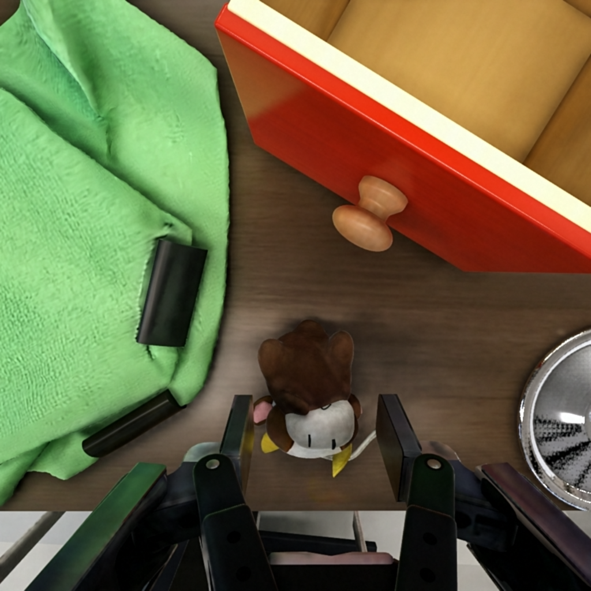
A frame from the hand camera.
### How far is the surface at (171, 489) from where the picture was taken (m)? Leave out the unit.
0.111

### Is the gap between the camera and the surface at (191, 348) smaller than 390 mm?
yes

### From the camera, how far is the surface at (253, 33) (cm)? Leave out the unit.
8.7

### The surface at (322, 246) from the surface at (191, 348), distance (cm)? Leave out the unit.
8.2

